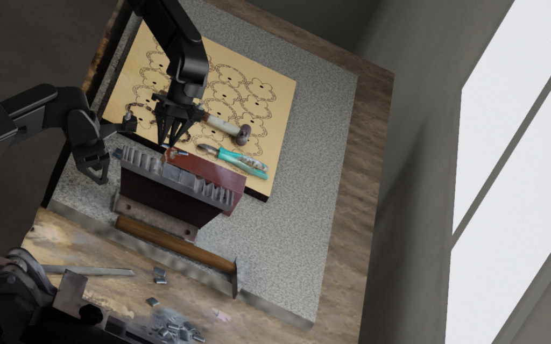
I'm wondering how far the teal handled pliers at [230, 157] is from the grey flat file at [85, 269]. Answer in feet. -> ~2 feet
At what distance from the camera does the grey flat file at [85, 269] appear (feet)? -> ~13 feet
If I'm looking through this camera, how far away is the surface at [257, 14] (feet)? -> ~17 feet
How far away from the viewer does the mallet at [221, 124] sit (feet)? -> ~15 feet
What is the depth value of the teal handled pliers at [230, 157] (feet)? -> ~15 feet
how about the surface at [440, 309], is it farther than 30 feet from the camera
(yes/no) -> No
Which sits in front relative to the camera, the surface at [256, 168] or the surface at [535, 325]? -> The surface at [535, 325]
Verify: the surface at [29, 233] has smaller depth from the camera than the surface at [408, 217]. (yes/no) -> Yes
